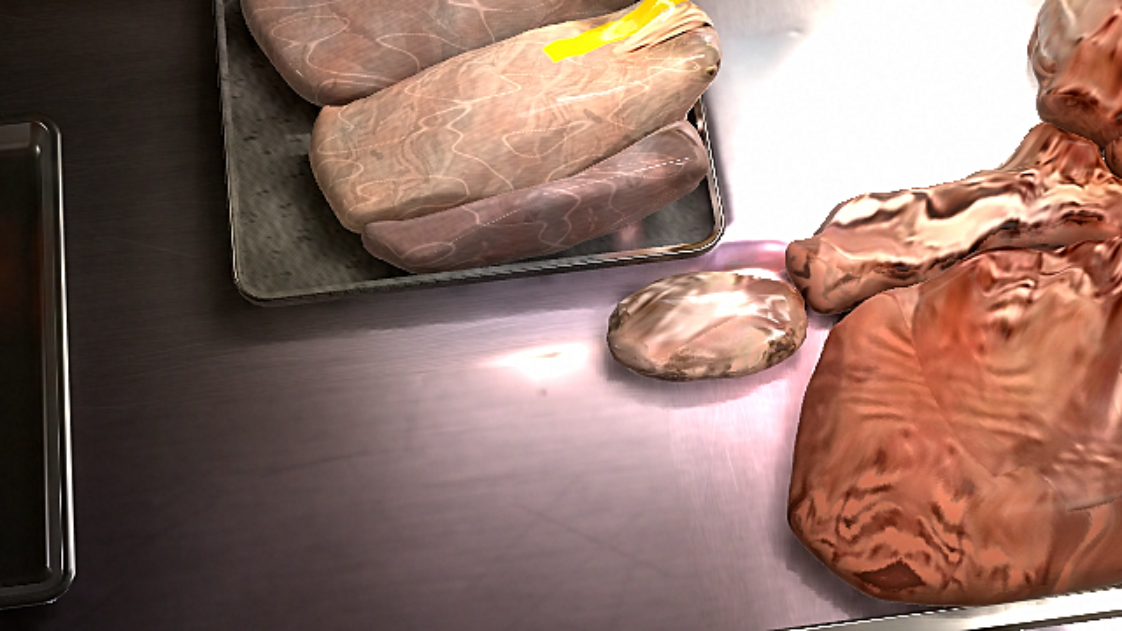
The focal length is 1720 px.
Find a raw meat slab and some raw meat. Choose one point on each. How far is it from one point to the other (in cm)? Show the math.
Raw meat slab: at (528, 209), depth ≈ 162.1 cm
Raw meat: at (707, 339), depth ≈ 162.6 cm
Offset in the image plane ≈ 20.8 cm
Depth offset = 162.6 − 162.1 = 0.5 cm
Distance = √(offset in the image plane² + depth offset²) = √(20.8² + 0.5²) = 20.8 cm
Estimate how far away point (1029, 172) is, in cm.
169.8
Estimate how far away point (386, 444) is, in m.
1.63
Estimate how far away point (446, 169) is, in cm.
163.5
